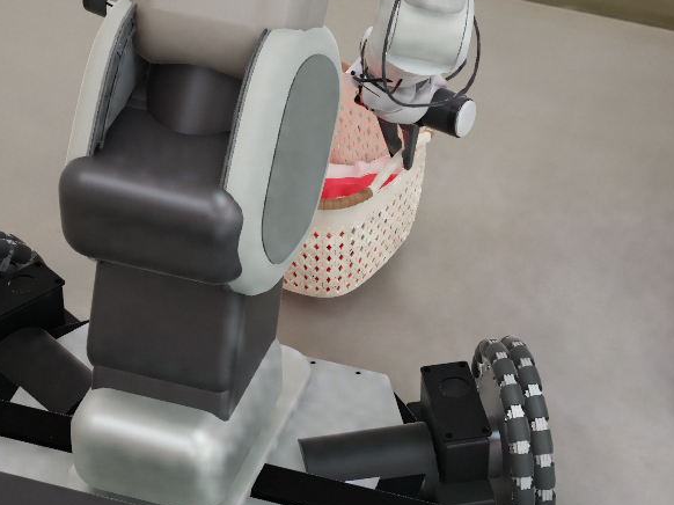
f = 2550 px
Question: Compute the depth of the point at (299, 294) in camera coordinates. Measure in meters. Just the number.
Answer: 2.75

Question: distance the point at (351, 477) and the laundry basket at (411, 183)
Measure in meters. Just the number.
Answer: 0.45

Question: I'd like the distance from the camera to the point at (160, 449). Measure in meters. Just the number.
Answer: 2.24

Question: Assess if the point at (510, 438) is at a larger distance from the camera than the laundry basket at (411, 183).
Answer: no

